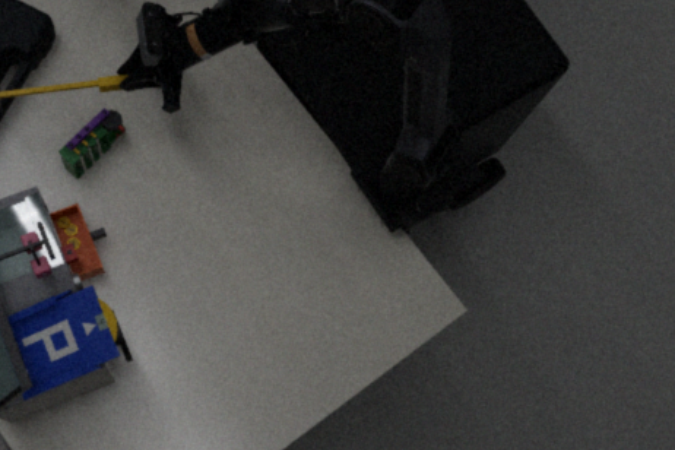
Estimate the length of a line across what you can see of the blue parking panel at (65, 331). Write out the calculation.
Physical size ≈ 9.3 cm
Opposite edges: (55, 305), (80, 366)
Apparent size = sqrt((80 - 55)^2 + (366 - 305)^2) = 66 px
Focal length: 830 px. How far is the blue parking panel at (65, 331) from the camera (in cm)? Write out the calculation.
Distance from the camera = focal length * physical size / apparent size = 830 * 9.3 / 66 = 117.0 cm
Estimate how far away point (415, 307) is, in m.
1.320
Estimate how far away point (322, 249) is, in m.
1.333
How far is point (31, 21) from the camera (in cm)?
132.6
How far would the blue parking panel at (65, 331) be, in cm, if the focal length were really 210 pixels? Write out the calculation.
Distance from the camera = focal length * physical size / apparent size = 210 * 9.3 / 66 = 29.6 cm
